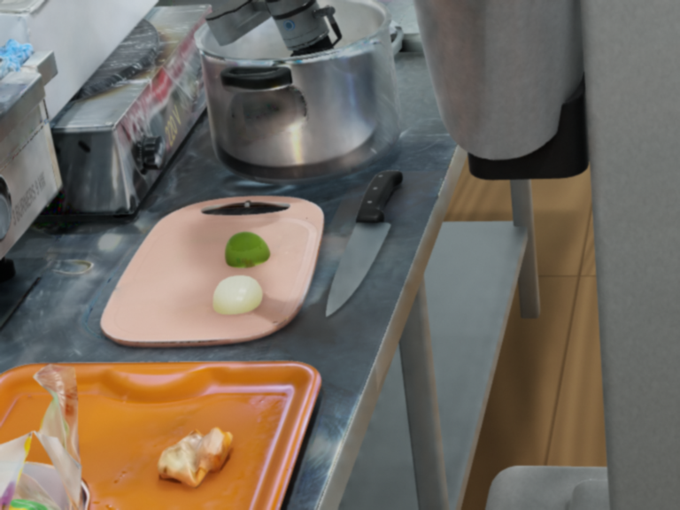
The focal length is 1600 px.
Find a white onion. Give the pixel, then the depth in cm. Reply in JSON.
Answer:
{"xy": [243, 297], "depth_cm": 169.4}

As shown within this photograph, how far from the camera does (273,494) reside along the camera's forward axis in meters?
1.366

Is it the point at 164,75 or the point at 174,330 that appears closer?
the point at 174,330

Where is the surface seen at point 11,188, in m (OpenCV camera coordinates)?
(-0.347, -0.071, 1.695)

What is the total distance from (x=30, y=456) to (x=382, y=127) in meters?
0.683

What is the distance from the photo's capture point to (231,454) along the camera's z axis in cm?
146.2

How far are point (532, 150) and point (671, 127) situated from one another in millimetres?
148

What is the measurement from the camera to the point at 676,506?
6.313 feet

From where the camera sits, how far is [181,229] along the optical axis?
1.897 metres

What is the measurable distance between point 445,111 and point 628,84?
0.196m

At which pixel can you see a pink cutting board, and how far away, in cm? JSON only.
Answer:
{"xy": [148, 303], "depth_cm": 174.0}

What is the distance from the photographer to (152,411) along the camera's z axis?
154.5 centimetres

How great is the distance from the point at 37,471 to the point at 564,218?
2493 mm

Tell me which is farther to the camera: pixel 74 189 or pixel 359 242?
pixel 74 189

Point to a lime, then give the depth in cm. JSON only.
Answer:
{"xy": [251, 248], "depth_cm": 178.6}

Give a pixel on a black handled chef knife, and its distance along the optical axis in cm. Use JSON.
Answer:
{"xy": [345, 284], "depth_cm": 172.7}

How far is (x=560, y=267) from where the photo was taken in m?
3.503

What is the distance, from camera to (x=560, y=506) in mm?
2227

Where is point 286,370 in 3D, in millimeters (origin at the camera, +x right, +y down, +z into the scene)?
(-52, 112, 1555)

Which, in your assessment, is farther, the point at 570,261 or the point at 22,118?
the point at 570,261

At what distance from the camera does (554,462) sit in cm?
285.4
